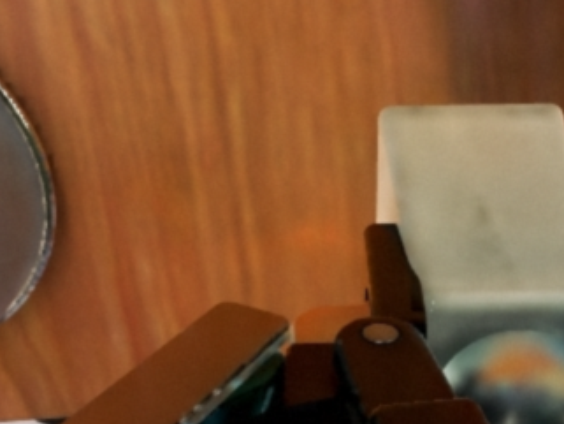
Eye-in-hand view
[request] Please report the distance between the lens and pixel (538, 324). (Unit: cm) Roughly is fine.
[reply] That's 14 cm.
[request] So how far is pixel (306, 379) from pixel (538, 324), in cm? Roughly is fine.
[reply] Best guess: 4 cm.
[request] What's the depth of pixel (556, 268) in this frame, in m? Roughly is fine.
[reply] It's roughly 0.15 m from the lens.
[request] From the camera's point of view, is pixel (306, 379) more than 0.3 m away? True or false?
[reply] false
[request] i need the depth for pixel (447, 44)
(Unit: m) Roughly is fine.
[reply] 0.24 m.
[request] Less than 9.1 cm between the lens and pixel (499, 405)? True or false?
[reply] false
